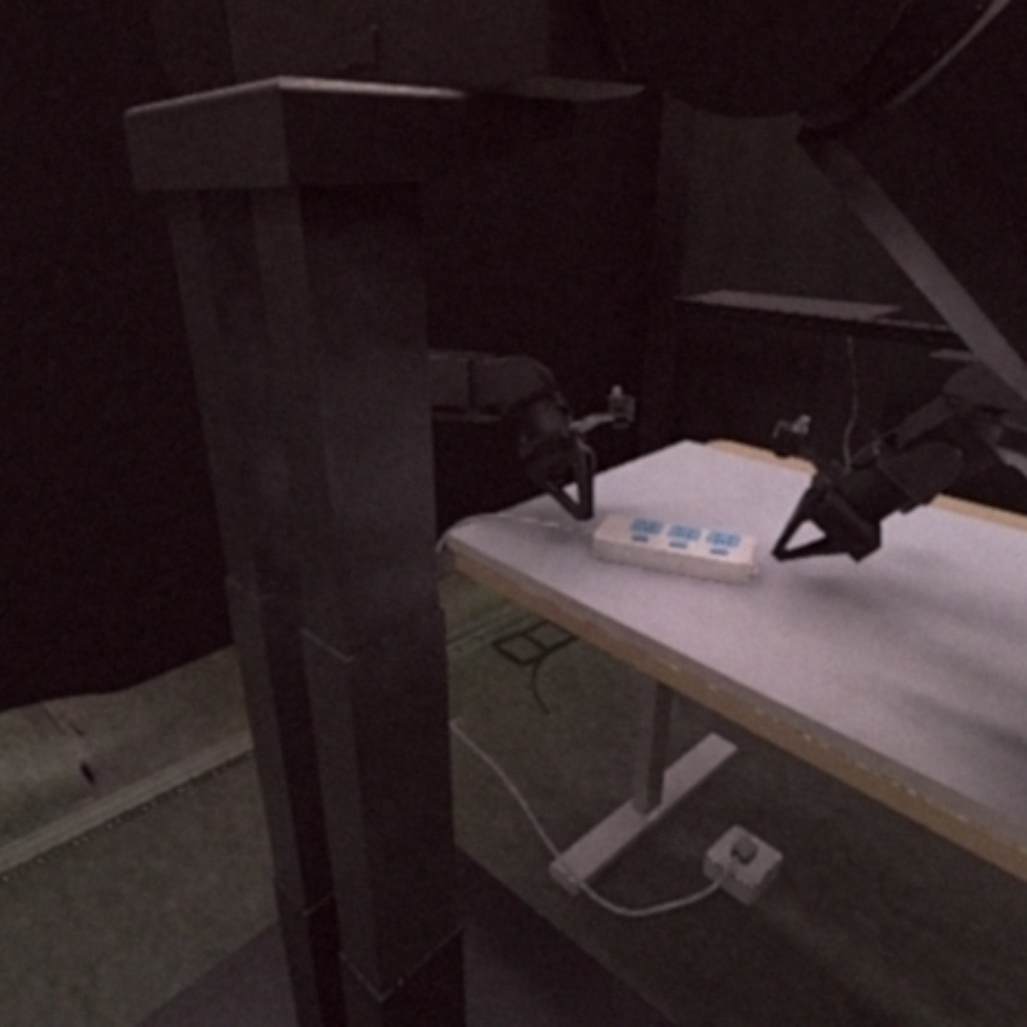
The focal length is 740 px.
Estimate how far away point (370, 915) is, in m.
0.493
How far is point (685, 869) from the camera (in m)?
1.297
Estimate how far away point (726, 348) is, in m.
2.124
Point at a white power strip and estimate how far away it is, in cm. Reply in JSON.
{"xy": [680, 548], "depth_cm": 79.6}
